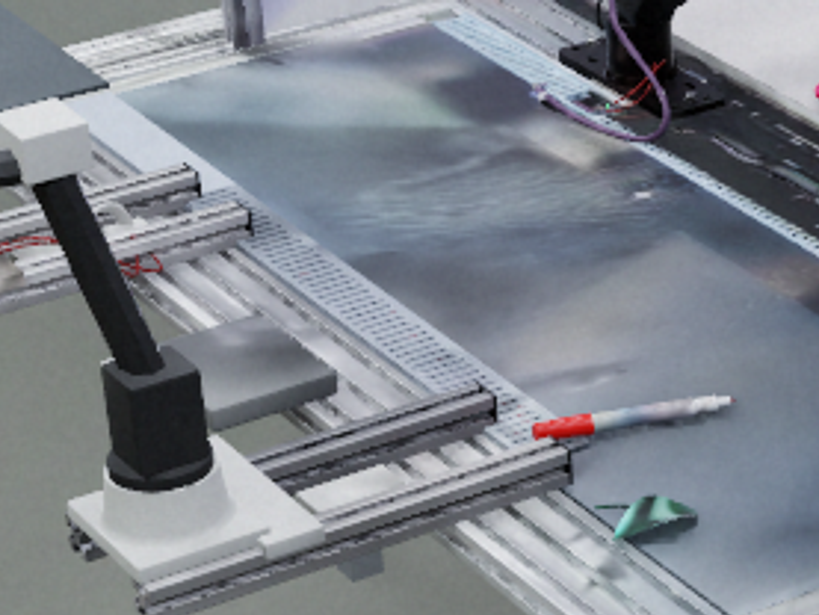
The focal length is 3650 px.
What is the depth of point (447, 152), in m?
3.29
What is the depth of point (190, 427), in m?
2.58
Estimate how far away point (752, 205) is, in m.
3.18
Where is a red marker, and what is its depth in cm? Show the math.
Location: (660, 415)
Opposite edges: (532, 433), (729, 403)
Size in pixels = √((729 − 532)² + (433 − 403)²) = 199 px
True size ≈ 15.9 cm
Distance from the camera = focal length × true size ÷ size in pixels = 3650 × 15.9 ÷ 199 = 291.6 cm
